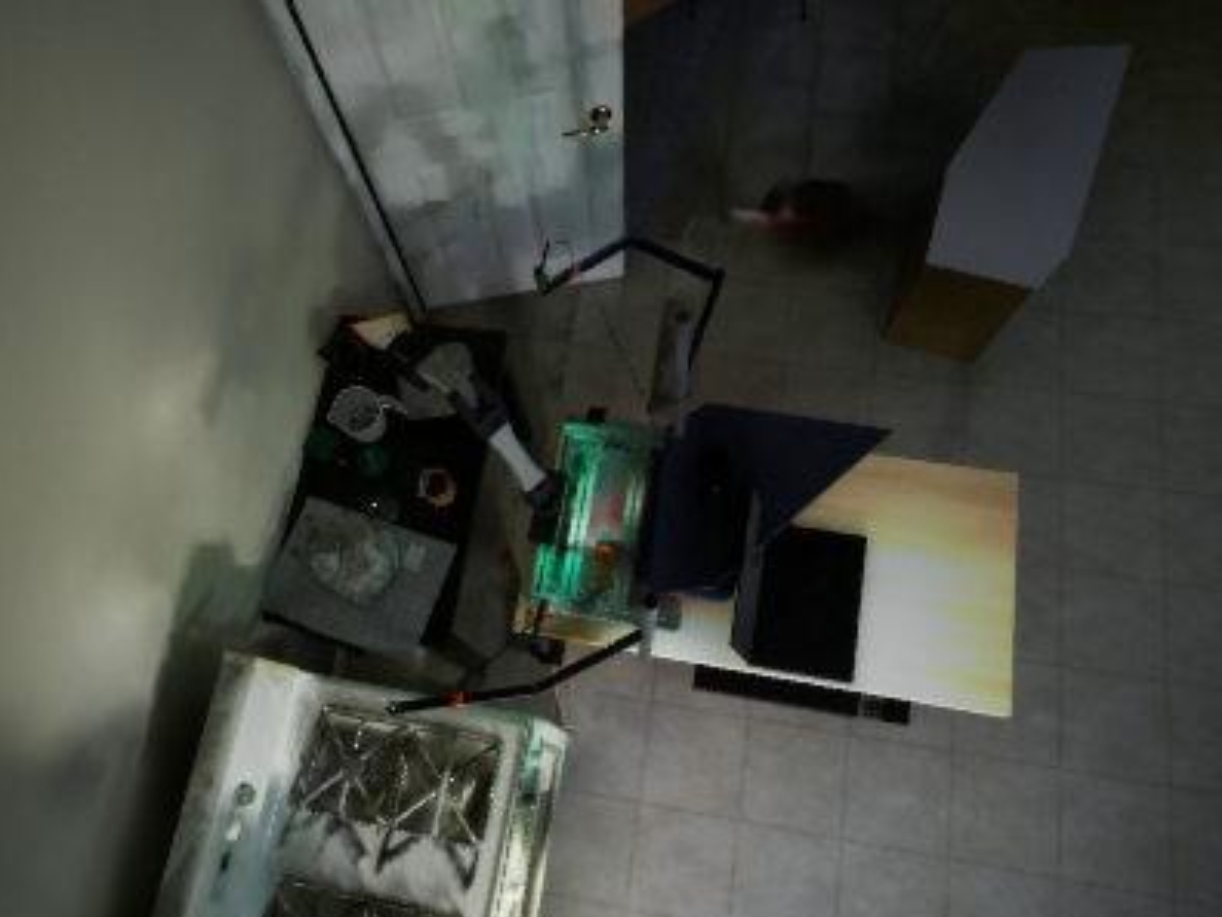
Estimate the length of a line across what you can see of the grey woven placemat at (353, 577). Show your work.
Real span ≈ 44.2 cm
Endpoints: (281, 552), (433, 605)
Apparent span = sqrt((433 - 281)^2 + (605 - 552)^2) = 161 px
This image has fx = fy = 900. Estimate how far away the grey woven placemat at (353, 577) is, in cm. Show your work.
Depth = focal length * real span / apparent span = 900 * 44.2 / 161 = 247.1 cm
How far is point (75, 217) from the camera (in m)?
1.490
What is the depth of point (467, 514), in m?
2.402
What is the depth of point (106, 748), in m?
1.774
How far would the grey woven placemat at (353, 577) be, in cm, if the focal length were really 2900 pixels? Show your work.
Depth = focal length * real span / apparent span = 2900 * 44.2 / 161 = 796.1 cm
